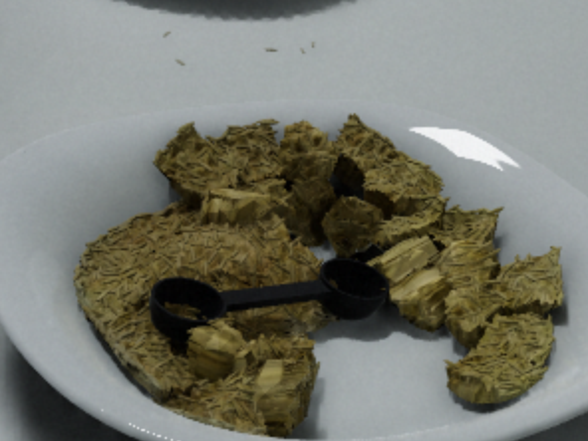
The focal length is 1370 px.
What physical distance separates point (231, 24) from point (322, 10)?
0.055m

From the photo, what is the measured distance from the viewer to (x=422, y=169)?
50.9cm

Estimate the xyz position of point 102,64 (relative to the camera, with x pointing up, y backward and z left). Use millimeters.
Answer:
(71, -645, 87)

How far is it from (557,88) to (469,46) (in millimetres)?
59

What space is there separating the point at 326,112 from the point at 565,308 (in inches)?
5.22

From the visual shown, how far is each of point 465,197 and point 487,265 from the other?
0.157 feet

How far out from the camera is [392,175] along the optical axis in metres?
0.504

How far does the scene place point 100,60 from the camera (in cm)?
64.8

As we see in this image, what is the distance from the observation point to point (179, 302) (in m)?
0.438

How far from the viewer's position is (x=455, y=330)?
0.452 meters

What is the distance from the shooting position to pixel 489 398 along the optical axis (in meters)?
0.418

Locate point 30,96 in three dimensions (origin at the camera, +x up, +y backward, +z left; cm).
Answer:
(5.3, -61.0, 11.2)

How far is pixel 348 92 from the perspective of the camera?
2.096ft

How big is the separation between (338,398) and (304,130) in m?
0.116

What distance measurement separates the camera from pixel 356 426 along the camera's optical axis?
0.415 metres

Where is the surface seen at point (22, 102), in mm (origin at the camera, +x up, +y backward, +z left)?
(50, -604, 115)

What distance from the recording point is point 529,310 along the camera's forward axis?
0.450m
